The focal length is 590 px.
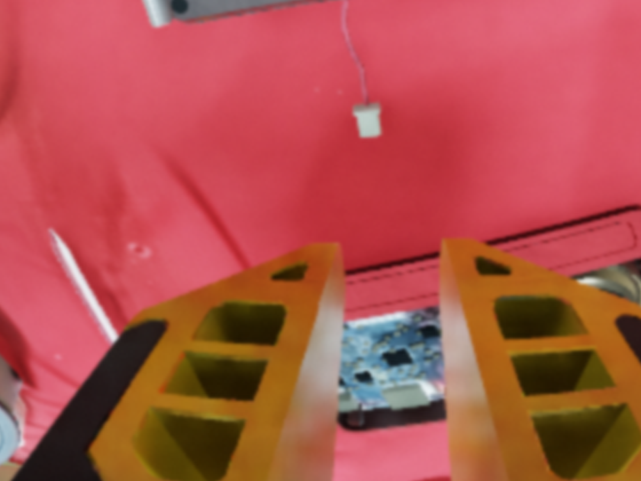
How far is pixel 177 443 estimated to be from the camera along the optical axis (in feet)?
0.226

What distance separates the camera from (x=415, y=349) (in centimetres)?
17.4

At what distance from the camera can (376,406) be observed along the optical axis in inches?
8.01

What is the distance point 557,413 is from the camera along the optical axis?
5.7 cm

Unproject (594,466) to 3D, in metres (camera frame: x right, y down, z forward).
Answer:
(0.033, 0.030, 0.065)

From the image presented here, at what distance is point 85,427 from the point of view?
0.059 m

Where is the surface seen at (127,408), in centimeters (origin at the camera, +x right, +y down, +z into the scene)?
(-2.2, 1.9, 6.2)

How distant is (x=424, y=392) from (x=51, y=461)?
15.3cm

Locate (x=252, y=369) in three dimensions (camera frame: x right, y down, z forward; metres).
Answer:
(-0.009, 0.016, 0.073)

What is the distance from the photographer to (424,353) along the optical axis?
176mm

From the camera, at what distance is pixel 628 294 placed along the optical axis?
0.485 feet

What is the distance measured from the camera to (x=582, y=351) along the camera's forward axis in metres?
0.066

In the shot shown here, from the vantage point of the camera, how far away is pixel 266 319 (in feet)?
0.279
